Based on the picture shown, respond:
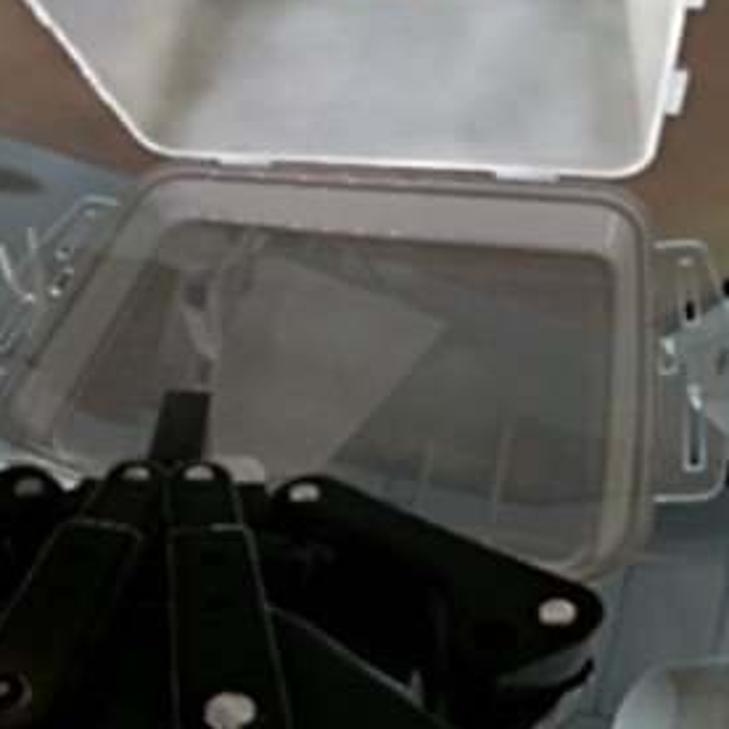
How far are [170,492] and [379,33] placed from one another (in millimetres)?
246

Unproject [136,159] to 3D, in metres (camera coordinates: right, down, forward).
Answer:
(-0.184, -0.164, 0.525)

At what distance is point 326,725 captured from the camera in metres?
0.075

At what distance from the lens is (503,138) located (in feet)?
0.863

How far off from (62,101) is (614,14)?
0.392 m

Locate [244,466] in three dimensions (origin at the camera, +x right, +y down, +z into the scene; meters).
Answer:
(-0.022, 0.020, 0.133)

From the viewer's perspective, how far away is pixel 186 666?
7.3 cm

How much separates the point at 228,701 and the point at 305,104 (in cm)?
26.3

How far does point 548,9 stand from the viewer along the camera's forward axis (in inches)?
10.82

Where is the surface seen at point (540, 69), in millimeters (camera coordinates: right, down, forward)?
(77, -116, 268)

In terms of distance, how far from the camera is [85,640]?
7.6 cm

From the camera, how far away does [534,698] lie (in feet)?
0.285

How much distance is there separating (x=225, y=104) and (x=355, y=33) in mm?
69

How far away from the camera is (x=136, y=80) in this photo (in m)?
0.270

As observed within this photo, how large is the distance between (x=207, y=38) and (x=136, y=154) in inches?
9.27

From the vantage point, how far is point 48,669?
6.9cm

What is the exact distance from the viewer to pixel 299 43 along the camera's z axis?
29.7cm
